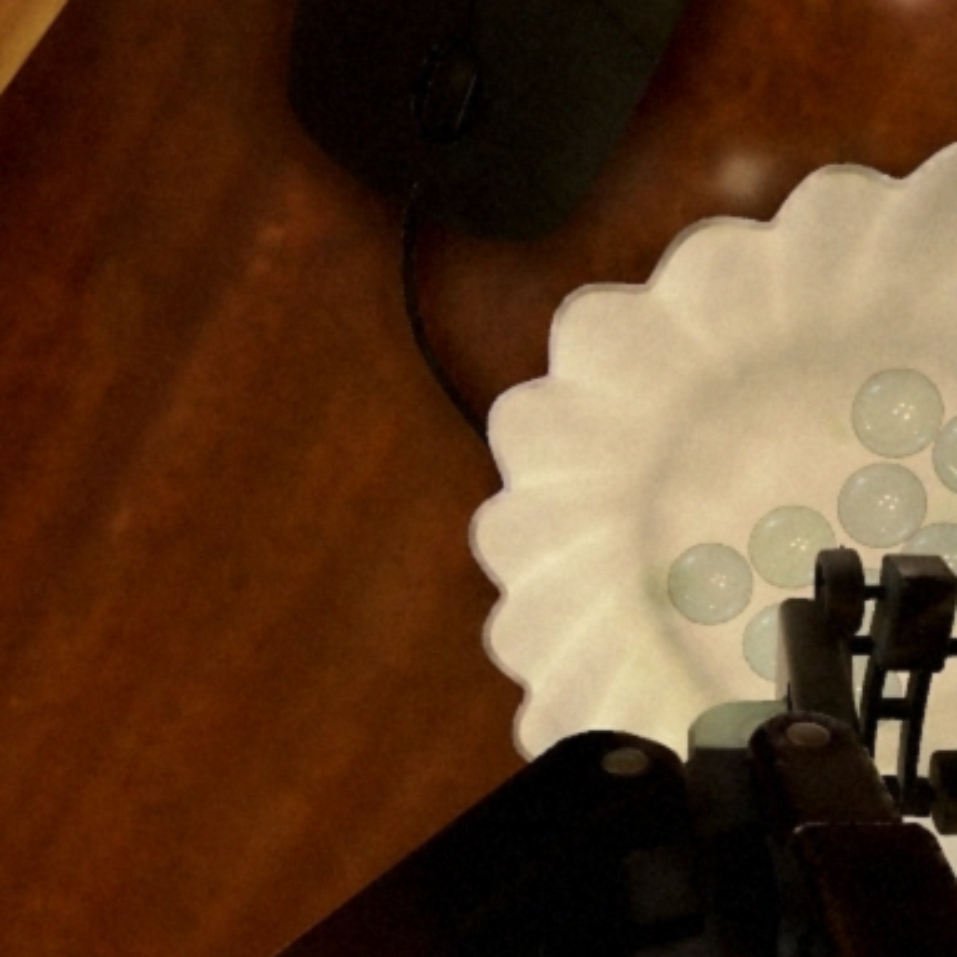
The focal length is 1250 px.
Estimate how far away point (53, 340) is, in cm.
25.1
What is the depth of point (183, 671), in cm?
27.8
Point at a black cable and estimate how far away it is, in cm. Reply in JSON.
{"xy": [419, 332], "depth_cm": 24.2}
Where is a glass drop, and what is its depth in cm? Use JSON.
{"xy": [880, 514], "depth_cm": 24.5}
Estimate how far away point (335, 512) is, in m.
0.263
